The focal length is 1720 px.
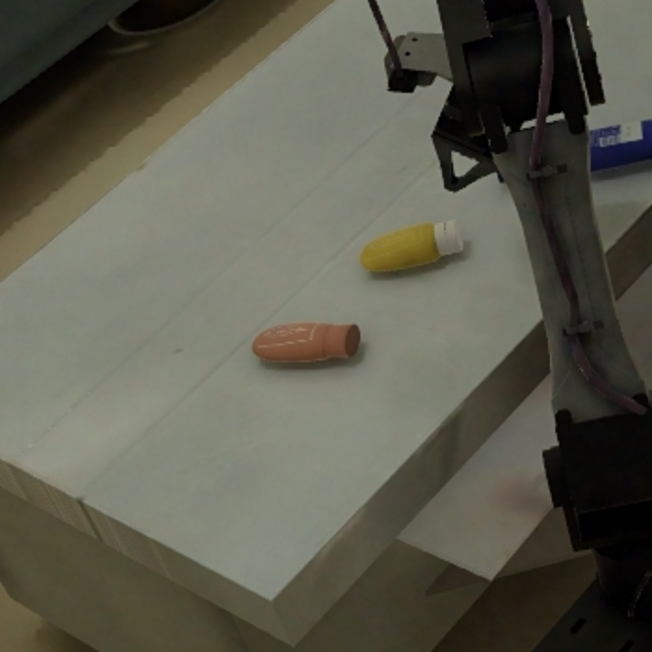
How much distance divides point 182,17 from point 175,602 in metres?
1.696

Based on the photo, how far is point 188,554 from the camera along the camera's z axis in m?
1.414

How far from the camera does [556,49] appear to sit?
1094 mm

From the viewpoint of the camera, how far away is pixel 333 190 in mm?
1766

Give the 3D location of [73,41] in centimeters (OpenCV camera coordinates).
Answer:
(-38.6, -43.4, 262.2)

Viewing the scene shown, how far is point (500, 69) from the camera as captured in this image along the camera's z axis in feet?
3.609

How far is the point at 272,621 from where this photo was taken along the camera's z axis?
1373mm

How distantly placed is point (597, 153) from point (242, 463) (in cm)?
45.5

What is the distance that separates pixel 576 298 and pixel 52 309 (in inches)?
30.50

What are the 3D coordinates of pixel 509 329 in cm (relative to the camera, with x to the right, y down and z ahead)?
(16.1, 0.3, 151.3)

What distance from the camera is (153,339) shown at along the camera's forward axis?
166.1 centimetres

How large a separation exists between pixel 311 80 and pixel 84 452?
592 mm

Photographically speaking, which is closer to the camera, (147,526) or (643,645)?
(643,645)

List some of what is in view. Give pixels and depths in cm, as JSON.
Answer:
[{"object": "orange-brown bottle", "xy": [285, 337], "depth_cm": 155.6}, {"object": "yellow bottle", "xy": [374, 257], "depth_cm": 161.9}, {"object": "blue bottle", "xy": [638, 140], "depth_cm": 162.0}]

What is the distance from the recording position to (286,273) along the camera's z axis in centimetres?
167.8

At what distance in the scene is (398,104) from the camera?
1856 mm

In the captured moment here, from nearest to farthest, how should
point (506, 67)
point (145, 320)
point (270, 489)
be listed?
point (506, 67), point (270, 489), point (145, 320)

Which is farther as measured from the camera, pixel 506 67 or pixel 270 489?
pixel 270 489
